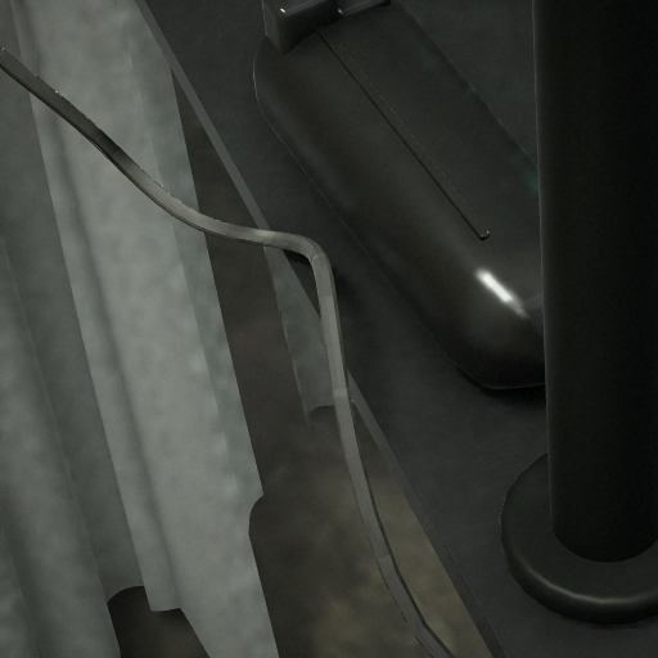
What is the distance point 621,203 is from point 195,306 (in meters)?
0.945

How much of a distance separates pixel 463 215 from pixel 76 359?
2.578 ft

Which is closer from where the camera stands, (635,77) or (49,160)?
(635,77)

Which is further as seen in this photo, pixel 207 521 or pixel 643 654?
pixel 207 521

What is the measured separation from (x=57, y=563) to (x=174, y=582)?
0.124 metres

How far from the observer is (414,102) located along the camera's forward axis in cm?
60.5

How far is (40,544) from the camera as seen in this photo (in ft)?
4.387

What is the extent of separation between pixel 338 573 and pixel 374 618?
4.2cm

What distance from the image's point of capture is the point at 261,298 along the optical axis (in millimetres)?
1674

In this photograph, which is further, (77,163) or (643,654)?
(77,163)

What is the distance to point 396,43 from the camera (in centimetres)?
61.9

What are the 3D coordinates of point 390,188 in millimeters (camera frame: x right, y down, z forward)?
(15, -36, 592)

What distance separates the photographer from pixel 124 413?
134.7 centimetres

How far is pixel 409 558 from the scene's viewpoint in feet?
5.003

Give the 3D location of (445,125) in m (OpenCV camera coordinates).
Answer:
(0.030, -0.052, 0.599)

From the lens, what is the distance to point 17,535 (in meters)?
1.336

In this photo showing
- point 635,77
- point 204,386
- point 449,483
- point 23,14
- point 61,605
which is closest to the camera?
point 635,77

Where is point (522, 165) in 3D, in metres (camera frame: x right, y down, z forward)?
(0.049, -0.041, 0.592)

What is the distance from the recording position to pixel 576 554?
0.552 m

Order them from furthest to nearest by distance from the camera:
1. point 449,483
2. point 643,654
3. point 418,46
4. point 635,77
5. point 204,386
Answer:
point 204,386, point 418,46, point 449,483, point 643,654, point 635,77

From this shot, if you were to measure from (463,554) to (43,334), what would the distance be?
2.562 feet

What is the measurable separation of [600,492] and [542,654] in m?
0.044

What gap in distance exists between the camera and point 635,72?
0.436m
